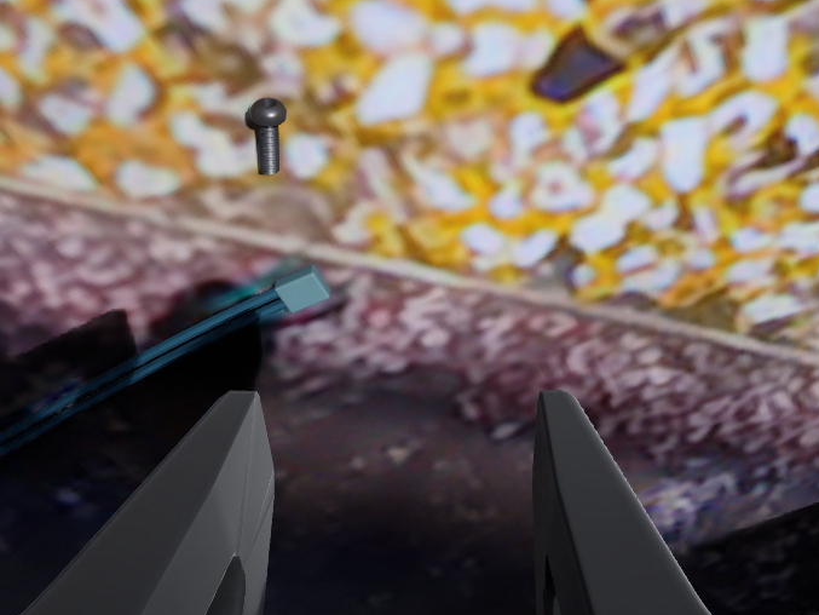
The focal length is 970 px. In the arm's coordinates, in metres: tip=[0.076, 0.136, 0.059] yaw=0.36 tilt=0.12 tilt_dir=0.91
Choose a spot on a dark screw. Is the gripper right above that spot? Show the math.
Dark screw: pixel (264, 109)
Going straight down, the gripper lands at: (370, 17)
Error right in the image ≈ -0.021 m
Error up in the image ≈ -0.015 m
Image right, in the arm's axes = (cos(yaw), sin(yaw)) = (cos(0.36), sin(0.36)) = (0.936, 0.352)
Image up, in the arm's axes = (-sin(yaw), cos(yaw)) = (-0.352, 0.936)
Move = error right × image right + error up × image up = -0.021 × (0.936, 0.352) + (-0.015) × (-0.352, 0.936) = (-0.014, -0.021) m
New position = tip + move = (0.076, 0.136) + (-0.014, -0.021) = (0.062, 0.115) m
Distance to move = √((-0.014)² + (-0.021)²) = 0.025 m
Lined up (within 0.02 m)? 0.025 ≥ 0.02, so no
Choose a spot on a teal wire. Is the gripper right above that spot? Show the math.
Teal wire: pixel (299, 295)
Going straight down, the gripper lands at: (370, 17)
Error right in the image ≈ -0.019 m
Error up in the image ≈ -0.062 m
Image right, in the arm's axes = (cos(yaw), sin(yaw)) = (cos(0.36), sin(0.36)) = (0.936, 0.352)
Image up, in the arm's axes = (-sin(yaw), cos(yaw)) = (-0.352, 0.936)
Move = error right × image right + error up × image up = -0.019 × (0.936, 0.352) + (-0.062) × (-0.352, 0.936) = (0.004, -0.065) m
New position = tip + move = (0.076, 0.136) + (0.004, -0.065) = (0.080, 0.071) m
Distance to move = √(0.004² + (-0.065)²) = 0.065 m
Lined up (within 0.02 m)? 0.065 ≥ 0.02, so no
